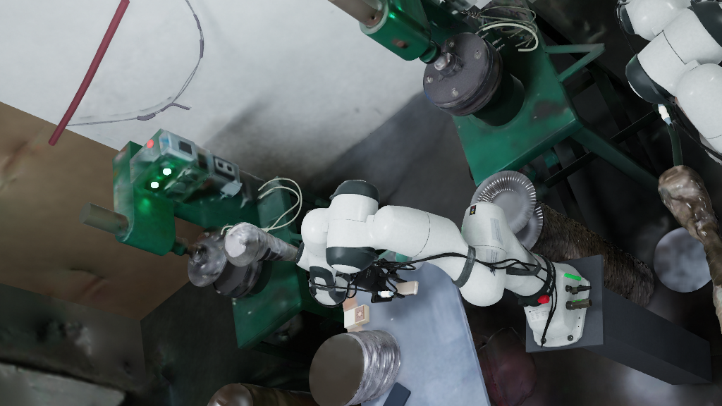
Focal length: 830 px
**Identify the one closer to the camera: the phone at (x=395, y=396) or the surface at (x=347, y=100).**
The phone at (x=395, y=396)

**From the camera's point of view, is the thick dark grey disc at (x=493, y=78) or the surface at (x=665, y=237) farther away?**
The surface at (x=665, y=237)

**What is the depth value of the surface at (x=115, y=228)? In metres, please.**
2.8 m

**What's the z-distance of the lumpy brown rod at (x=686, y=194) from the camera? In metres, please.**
2.3 m

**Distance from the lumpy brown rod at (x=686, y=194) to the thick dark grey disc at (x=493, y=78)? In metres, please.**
0.6 m

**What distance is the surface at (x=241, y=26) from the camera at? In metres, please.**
3.5 m

